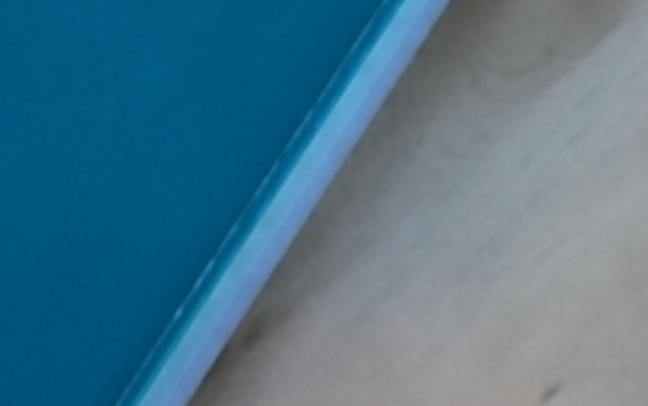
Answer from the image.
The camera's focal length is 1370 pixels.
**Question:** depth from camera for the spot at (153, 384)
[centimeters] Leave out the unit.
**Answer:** 13.3

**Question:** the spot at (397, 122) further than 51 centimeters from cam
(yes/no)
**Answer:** no

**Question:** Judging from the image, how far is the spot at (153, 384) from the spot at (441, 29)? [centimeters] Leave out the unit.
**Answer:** 9.7

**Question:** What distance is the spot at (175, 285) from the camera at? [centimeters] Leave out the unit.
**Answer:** 20.2

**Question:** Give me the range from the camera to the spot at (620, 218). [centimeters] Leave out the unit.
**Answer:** 20.3

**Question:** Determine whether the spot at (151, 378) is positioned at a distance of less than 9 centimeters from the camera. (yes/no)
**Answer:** no

